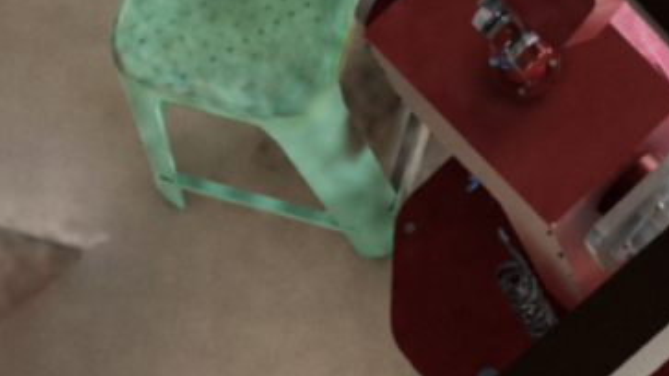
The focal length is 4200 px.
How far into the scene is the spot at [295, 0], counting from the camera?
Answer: ~4.90 m
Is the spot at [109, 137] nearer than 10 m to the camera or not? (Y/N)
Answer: Y
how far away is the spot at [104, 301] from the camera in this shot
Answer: ~5.44 m
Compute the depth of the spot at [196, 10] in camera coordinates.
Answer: ~4.91 m
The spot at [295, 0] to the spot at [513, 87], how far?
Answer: ~1.01 m
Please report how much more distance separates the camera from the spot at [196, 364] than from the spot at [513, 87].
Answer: ~1.49 m
